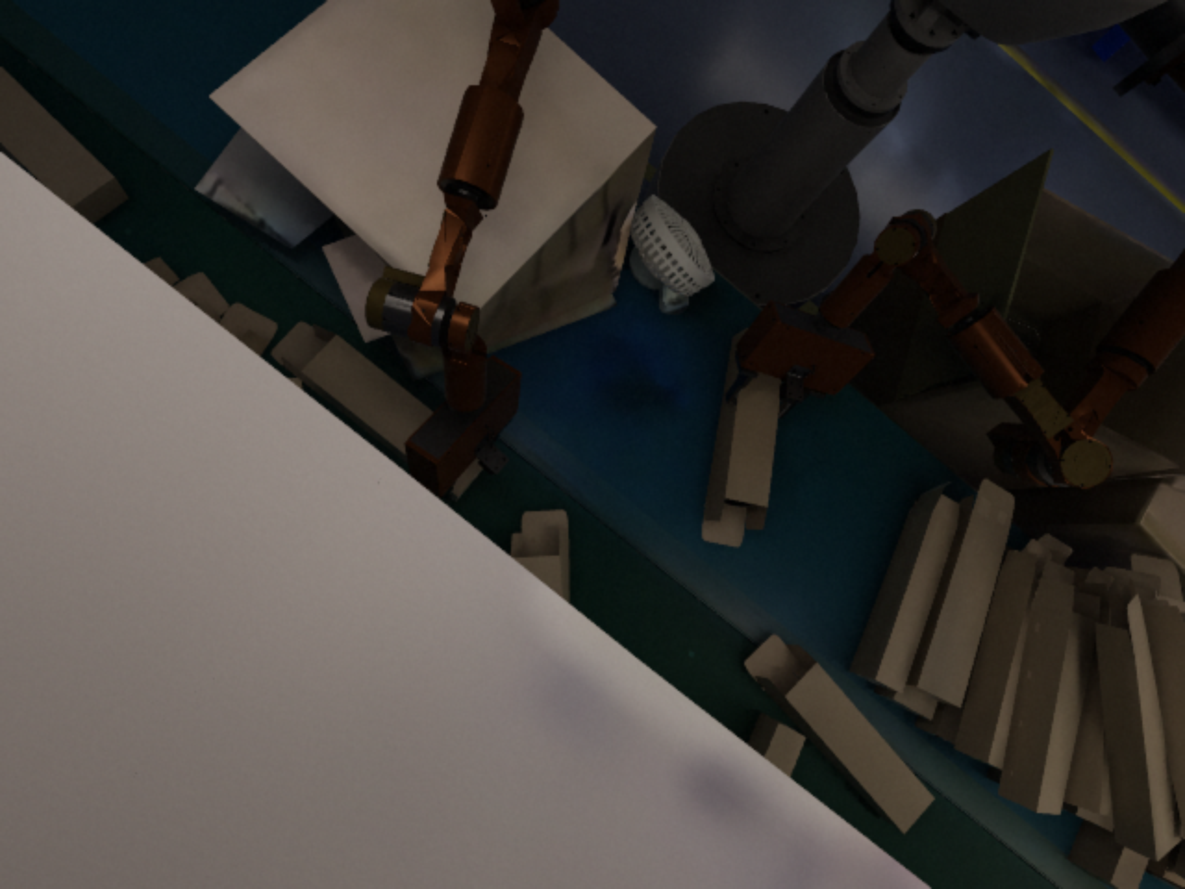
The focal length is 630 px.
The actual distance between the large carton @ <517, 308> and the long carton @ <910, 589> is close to 68.0 centimetres.
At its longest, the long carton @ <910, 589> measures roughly 30.8 centimetres.
